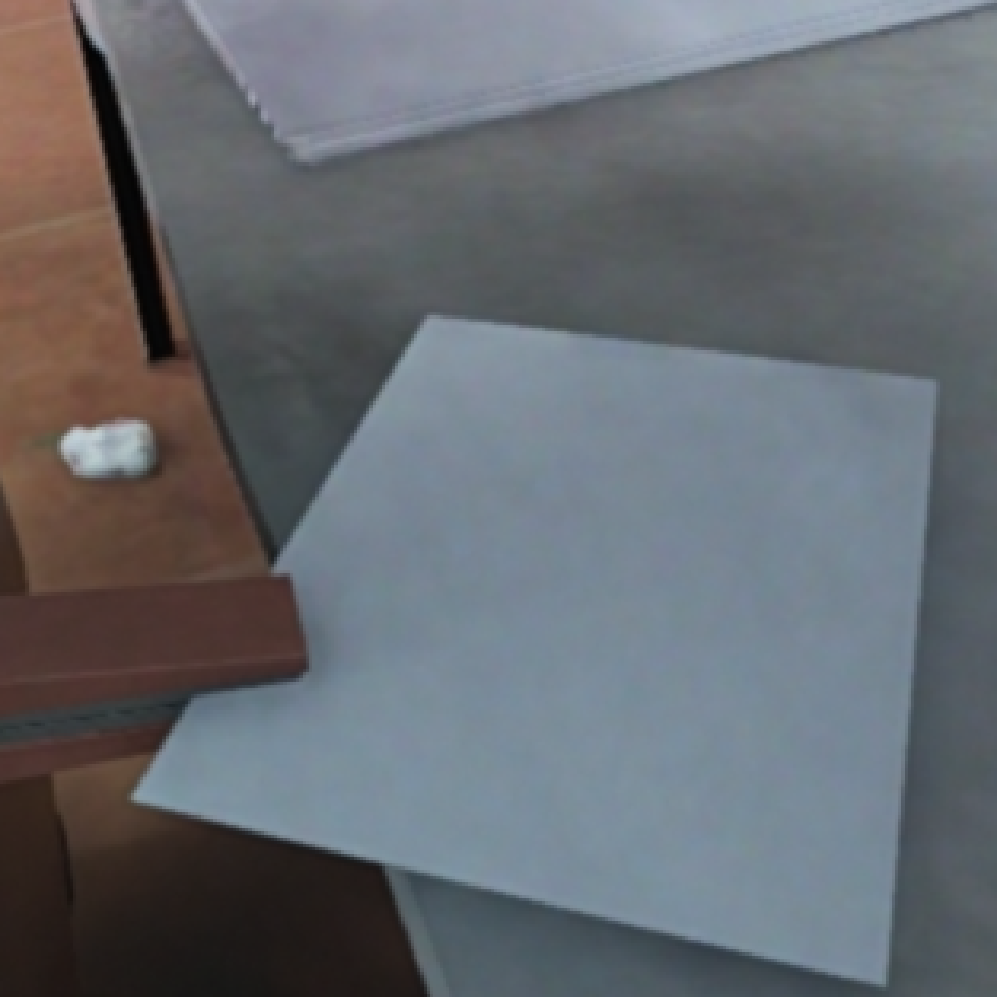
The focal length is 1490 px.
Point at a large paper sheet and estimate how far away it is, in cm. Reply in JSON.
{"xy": [374, 27], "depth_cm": 53.1}
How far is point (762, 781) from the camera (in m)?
0.215
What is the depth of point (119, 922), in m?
0.796
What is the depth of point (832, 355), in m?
0.346
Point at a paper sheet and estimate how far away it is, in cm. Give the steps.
Position in the image: (667, 664)
Opposite edges: (293, 532), (910, 684)
Apparent size = √((910 − 293)² + (684 − 532)²) = 635 px
Real size ≈ 10.6 cm
Distance from the camera = focal length × real size ÷ apparent size = 1490 × 10.6 ÷ 635 = 24.9 cm
